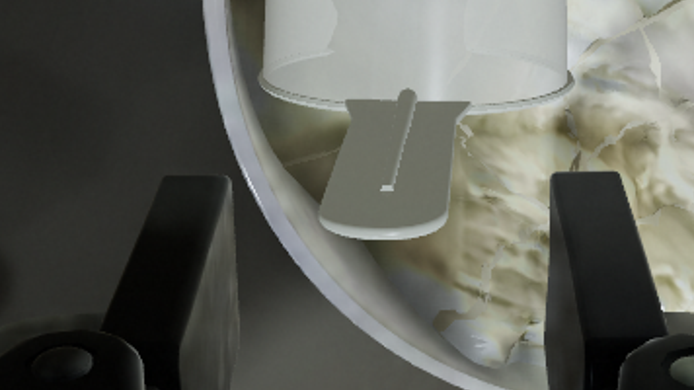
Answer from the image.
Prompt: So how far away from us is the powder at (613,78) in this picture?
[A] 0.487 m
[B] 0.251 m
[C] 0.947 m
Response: [B] 0.251 m

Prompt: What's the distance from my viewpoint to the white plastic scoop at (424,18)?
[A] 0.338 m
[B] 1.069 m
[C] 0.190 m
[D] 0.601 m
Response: [C] 0.190 m

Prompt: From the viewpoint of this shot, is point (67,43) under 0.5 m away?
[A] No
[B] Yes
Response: [B] Yes

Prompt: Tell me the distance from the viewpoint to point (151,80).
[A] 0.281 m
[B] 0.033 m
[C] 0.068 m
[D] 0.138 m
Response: [A] 0.281 m

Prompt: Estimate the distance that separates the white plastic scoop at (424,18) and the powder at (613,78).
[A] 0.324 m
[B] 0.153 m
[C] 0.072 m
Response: [C] 0.072 m

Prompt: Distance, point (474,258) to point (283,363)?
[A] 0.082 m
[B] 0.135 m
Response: [A] 0.082 m

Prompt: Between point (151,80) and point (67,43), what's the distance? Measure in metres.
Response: 0.018 m

